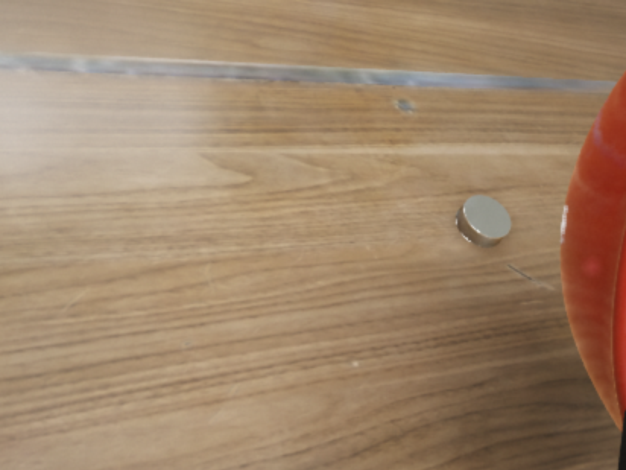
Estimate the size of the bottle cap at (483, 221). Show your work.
Actual size ≈ 3.7 cm
Edges: (463, 204), (502, 238)
Apparent size = √((502 - 463)² + (238 - 204)²) = 52 px
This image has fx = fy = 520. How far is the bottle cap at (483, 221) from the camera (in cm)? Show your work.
Distance = focal length × actual size / apparent size = 520 × 3.7 / 52 = 37.0 cm
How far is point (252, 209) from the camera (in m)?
0.337
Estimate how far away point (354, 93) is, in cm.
42.0
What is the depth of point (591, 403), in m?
0.333
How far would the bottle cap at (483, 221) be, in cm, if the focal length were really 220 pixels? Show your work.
Distance = focal length × actual size / apparent size = 220 × 3.7 / 52 = 15.7 cm
